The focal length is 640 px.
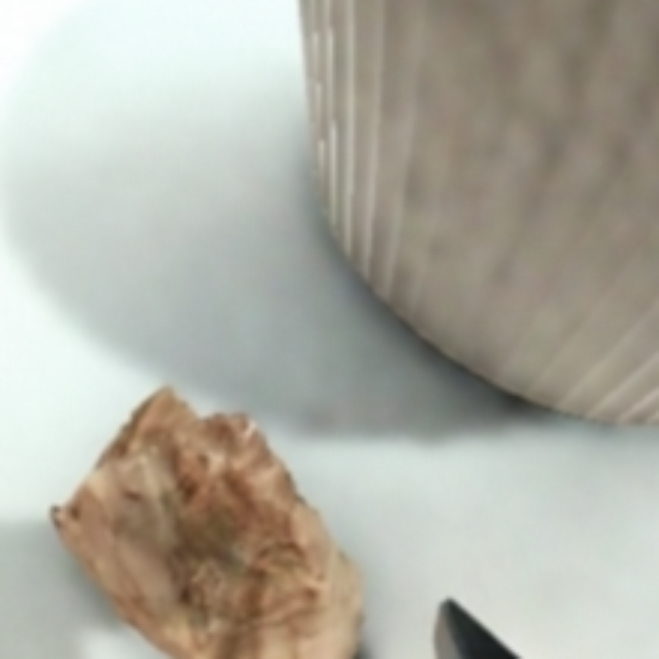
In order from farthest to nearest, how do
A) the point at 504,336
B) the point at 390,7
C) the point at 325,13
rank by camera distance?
the point at 504,336 → the point at 325,13 → the point at 390,7

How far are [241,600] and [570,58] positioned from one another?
0.109 m

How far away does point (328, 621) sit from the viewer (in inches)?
4.51

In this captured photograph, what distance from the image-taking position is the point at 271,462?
122mm

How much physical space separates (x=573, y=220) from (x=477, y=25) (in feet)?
0.125

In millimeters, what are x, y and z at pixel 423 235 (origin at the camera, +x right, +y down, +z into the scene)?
(21, -21, 142)

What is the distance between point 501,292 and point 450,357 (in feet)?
0.132

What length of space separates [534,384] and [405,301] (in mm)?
40

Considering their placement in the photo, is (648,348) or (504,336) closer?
(648,348)

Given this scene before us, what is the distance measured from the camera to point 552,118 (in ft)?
0.306

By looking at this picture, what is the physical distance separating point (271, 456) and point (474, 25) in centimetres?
8.5

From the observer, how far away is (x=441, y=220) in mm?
132

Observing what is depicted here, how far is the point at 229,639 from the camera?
0.363 ft

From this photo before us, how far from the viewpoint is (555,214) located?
10.9cm

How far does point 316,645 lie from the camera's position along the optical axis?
0.113 m

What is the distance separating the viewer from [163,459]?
11.5 cm

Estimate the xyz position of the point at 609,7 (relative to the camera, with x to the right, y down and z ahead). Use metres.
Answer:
(0.037, -0.042, 0.072)

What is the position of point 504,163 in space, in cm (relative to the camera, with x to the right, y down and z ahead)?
(3.1, -2.9, 10.7)

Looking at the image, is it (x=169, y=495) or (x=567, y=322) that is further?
(x=567, y=322)

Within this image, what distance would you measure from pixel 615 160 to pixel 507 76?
0.021 metres

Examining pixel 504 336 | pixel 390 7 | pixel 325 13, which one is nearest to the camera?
pixel 390 7

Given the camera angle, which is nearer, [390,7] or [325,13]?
[390,7]

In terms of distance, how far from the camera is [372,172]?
0.144 meters
